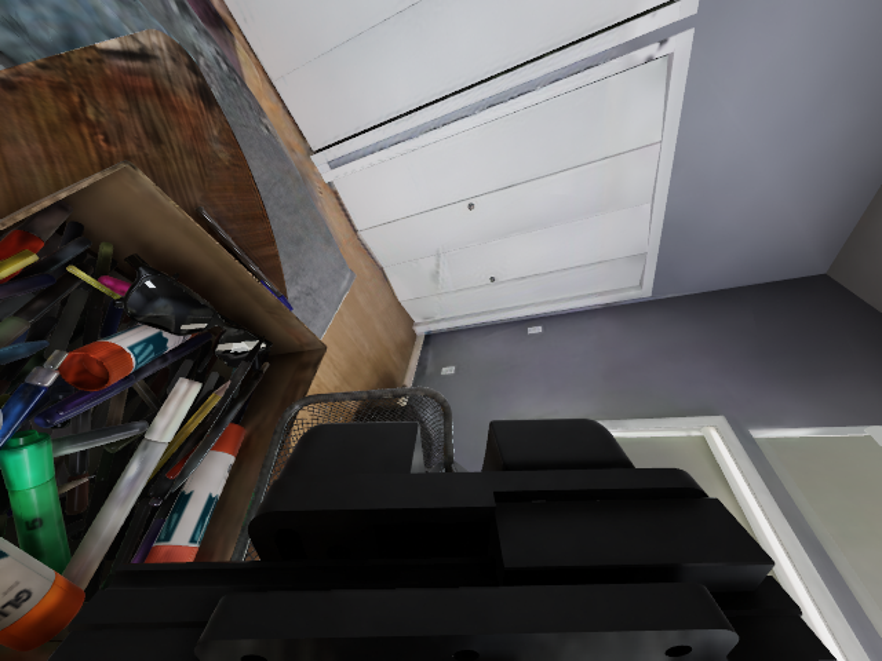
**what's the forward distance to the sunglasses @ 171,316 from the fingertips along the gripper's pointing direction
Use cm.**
Still 10.0 cm.

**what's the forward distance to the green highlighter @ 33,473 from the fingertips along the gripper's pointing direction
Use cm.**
Still 1.0 cm.

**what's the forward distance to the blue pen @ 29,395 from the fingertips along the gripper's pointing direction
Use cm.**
Still 2.5 cm.

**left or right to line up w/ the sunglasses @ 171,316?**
It's left for the sunglasses @ 171,316.

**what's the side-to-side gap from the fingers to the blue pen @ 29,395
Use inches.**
Approximately 8.8 in to the left.

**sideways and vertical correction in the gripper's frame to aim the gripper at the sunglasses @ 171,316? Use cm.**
Move the gripper 20.1 cm to the left and 4.4 cm up.

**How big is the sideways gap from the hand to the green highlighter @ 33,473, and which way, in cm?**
22.7 cm to the left, more or less.

